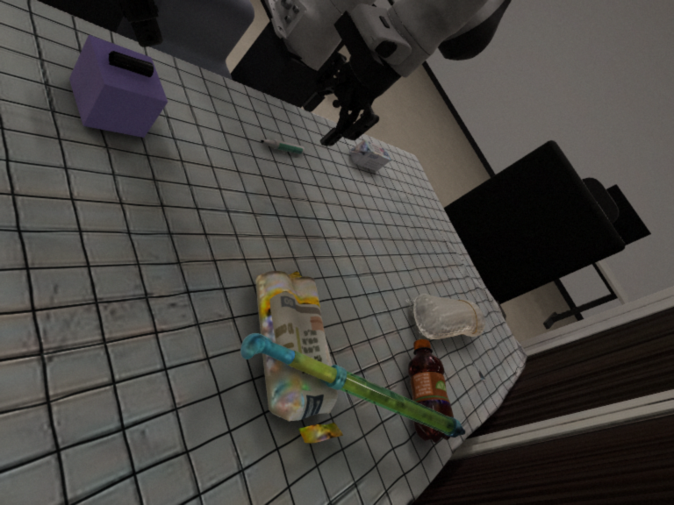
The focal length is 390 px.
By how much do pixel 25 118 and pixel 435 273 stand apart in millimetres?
785

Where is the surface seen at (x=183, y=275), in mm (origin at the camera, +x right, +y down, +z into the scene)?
(-170, 26, 437)

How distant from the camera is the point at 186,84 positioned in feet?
1.989

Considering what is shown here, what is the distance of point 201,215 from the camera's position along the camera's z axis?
49.8cm

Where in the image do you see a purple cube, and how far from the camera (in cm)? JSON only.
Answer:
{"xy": [131, 97], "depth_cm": 42.8}

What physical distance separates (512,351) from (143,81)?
1.008 meters

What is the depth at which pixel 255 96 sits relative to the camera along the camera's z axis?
73.8 cm

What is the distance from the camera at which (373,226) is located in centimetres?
81.9

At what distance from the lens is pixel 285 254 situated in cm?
57.7

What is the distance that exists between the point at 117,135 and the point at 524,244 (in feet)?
4.852

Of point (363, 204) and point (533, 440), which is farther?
point (363, 204)

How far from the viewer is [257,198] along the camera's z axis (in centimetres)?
59.4

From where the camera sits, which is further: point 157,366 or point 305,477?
point 305,477

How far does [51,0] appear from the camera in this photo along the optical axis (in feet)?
2.083

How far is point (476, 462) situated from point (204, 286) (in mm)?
590

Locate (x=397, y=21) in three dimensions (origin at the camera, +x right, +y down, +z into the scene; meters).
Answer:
(0.083, -0.314, 0.533)

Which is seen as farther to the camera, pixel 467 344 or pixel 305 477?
pixel 467 344

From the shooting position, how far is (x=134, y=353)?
35.9 centimetres
